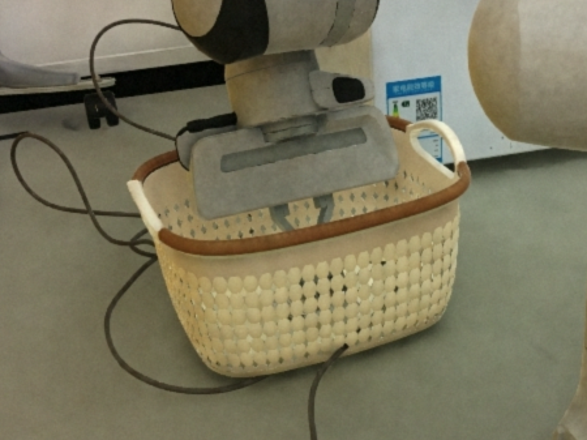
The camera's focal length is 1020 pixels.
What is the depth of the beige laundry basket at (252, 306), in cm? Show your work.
Real size: about 26.6 cm
Edges: (161, 271), (459, 223)
Size in the image = sqrt((459 - 161)^2 + (271 - 223)^2) = 302 px
Distance from the camera = focal length * real size / size in the image = 1020 * 26.6 / 302 = 89.8 cm
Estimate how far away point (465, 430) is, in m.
0.833
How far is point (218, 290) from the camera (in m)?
0.843
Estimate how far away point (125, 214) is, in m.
1.222
